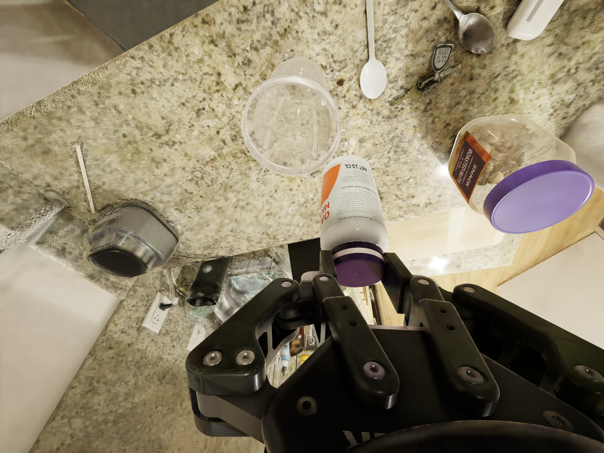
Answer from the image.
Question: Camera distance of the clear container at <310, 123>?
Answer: The camera is 37.2 cm from the clear container at <310, 123>.

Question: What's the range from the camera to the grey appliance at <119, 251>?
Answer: It's about 54.2 cm away.

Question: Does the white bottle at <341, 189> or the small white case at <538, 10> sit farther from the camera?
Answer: The more distant is the small white case.

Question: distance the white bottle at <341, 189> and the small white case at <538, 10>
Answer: Estimated: 37.5 cm.

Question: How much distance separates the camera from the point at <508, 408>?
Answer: Depth: 6.3 cm.

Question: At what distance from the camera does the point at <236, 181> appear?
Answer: Roughly 54.1 cm.

